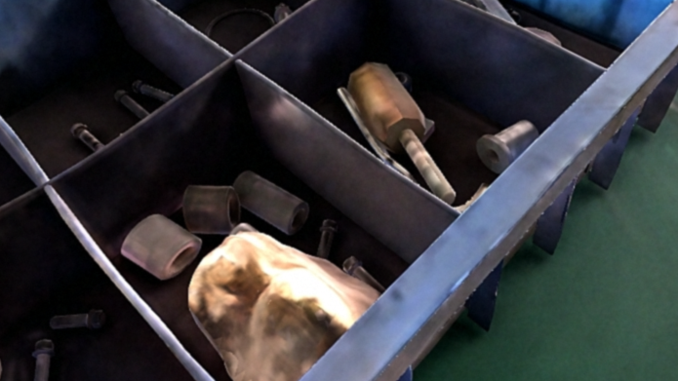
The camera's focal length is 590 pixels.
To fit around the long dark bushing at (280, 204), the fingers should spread 1.8cm.
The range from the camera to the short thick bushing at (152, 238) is 28.4cm.
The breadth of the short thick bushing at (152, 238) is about 3.2cm.
